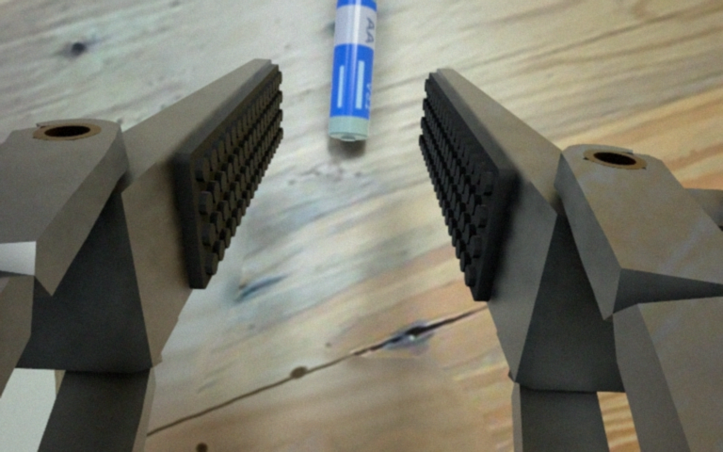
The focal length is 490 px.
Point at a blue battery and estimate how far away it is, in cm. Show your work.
Pixel: (359, 27)
Opposite edges: (332, 68), (372, 71)
Span in pixels = √((372 - 332)² + (71 - 68)²) = 40 px
True span ≈ 1.4 cm
Distance = focal length · true span / span in pixels = 490 · 1.4 / 40 = 17.1 cm
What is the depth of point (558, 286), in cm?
5.1
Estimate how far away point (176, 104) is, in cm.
7.9
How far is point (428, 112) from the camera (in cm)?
11.7
